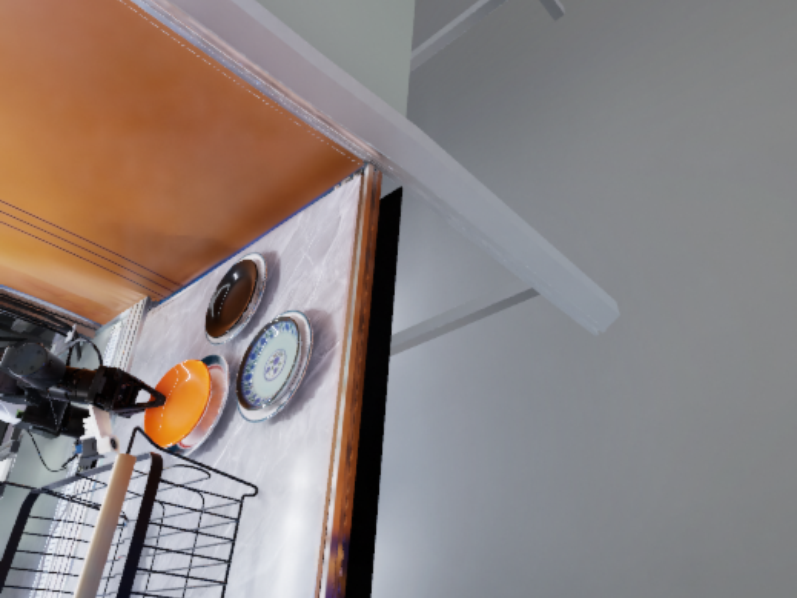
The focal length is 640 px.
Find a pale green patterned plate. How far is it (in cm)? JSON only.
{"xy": [275, 371], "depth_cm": 96.2}
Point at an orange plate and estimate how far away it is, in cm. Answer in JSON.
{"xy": [192, 375], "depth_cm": 108.1}
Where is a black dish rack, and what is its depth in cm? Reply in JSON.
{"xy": [106, 515], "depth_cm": 69.8}
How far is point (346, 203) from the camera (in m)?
1.046
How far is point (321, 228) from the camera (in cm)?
106.3
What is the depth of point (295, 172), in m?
1.140
